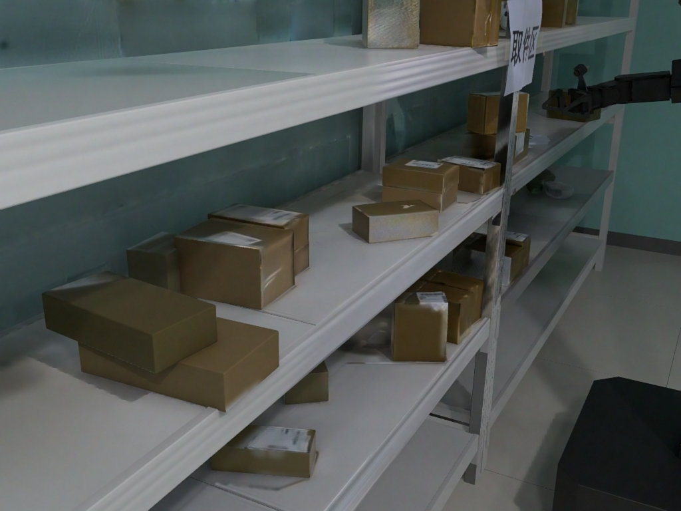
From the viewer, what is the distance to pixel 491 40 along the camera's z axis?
57.75 inches

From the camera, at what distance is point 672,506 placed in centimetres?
170.0

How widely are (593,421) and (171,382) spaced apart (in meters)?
1.49

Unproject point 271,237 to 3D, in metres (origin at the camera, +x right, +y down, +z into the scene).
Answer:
(-0.108, -0.029, 1.160)

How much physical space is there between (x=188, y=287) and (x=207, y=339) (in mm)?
295

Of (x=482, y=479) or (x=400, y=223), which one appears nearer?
(x=400, y=223)

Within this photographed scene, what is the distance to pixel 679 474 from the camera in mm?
1813

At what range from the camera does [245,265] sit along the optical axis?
43.98 inches

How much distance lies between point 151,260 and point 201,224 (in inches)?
4.38

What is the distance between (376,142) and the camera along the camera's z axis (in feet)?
6.67

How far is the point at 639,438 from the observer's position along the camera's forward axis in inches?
76.99

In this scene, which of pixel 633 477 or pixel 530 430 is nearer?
pixel 633 477

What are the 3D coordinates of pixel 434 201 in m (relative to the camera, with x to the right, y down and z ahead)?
(0.208, -0.120, 1.639)

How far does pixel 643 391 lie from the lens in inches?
86.15

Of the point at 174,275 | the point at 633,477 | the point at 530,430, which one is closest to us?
the point at 174,275

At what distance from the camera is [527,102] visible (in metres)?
2.09

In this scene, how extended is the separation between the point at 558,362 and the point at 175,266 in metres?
2.08
